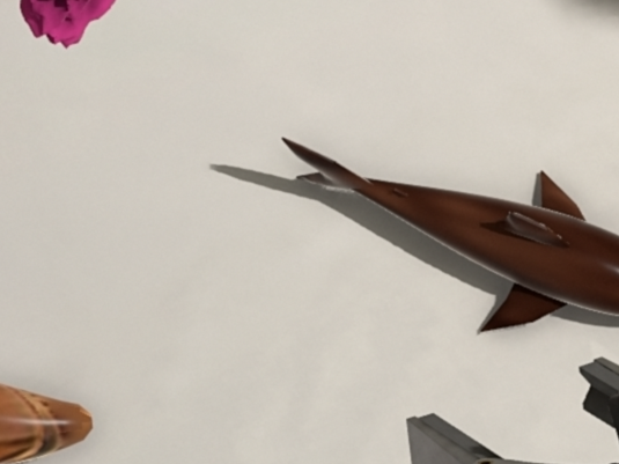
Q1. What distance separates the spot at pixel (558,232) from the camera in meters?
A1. About 2.16 meters

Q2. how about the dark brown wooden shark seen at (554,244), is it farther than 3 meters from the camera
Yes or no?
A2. No

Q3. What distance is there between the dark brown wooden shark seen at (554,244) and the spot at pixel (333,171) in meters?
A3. About 0.10 meters

